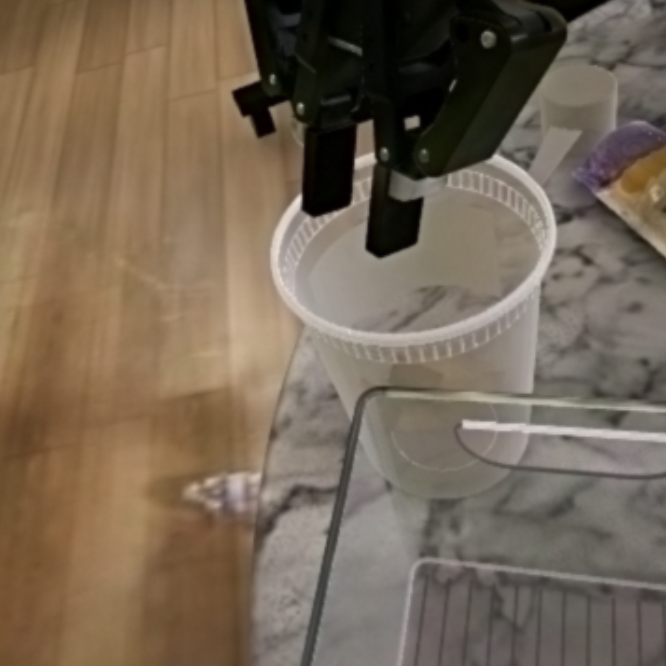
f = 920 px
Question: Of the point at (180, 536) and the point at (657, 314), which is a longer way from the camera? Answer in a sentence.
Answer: Given the point at (180, 536) and the point at (657, 314), the farther one from the lens is the point at (180, 536).

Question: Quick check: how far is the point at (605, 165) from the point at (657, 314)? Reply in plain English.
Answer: Straight-line distance, the point at (605, 165) to the point at (657, 314): 0.105 m.

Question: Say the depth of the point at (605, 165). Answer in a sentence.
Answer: Looking through the camera, the point at (605, 165) is about 0.561 m away.

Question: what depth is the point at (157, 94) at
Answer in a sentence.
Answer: The depth of the point at (157, 94) is 2.178 m.

